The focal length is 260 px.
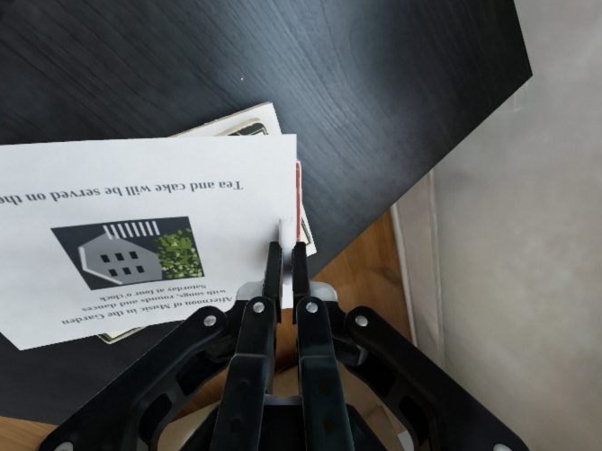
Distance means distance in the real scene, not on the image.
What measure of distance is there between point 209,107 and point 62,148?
88 mm

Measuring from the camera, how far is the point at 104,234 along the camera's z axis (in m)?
0.131

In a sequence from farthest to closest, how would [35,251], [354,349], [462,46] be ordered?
[462,46]
[35,251]
[354,349]

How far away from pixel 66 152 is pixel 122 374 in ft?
0.301

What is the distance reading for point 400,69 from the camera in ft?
0.634

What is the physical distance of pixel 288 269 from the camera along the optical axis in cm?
14.0

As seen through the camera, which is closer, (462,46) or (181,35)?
(181,35)

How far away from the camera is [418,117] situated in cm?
21.6

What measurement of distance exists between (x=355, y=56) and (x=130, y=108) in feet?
0.505

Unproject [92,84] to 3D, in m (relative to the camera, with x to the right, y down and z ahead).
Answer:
(-0.122, -0.083, 0.144)

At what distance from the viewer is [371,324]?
9.9 cm

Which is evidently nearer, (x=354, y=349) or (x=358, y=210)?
(x=354, y=349)

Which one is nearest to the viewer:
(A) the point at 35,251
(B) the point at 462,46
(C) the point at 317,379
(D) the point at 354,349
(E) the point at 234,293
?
(C) the point at 317,379

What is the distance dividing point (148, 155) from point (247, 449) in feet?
0.368

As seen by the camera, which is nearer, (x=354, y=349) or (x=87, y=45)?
(x=354, y=349)

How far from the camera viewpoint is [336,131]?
20.1 cm

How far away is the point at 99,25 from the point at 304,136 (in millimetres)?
135

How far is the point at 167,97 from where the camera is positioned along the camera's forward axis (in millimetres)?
158

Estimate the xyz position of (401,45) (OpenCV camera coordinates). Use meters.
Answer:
(0.072, -0.130, 0.185)

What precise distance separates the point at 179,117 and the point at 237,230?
0.089 m

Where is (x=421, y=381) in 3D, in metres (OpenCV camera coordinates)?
(0.037, 0.048, 0.084)

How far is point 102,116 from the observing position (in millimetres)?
152

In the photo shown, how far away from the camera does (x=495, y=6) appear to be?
0.192 metres
